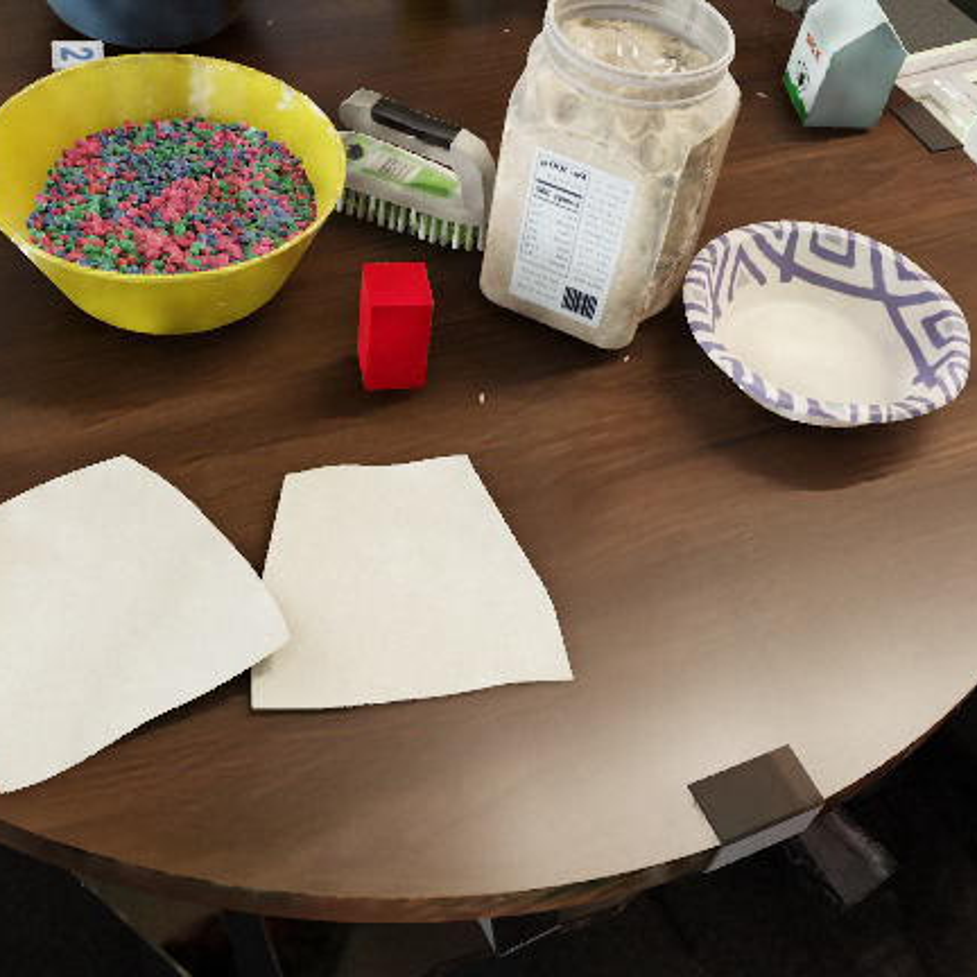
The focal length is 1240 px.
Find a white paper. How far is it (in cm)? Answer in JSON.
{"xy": [353, 593], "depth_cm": 53.5}
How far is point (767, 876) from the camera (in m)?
1.625
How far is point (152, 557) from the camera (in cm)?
53.4
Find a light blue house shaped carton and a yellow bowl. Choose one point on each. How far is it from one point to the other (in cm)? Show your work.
Light blue house shaped carton: pixel (858, 64), depth ~ 76.8 cm
Yellow bowl: pixel (21, 118), depth ~ 62.2 cm
Difference in the image plane ~ 46.9 cm
Depth difference = 76.8 - 62.2 = 14.6 cm
Distance = sqrt(difference in the image plane**2 + depth difference**2) = sqrt(46.9**2 + 14.6**2) = 49.1 cm
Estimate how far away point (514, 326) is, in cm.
65.3
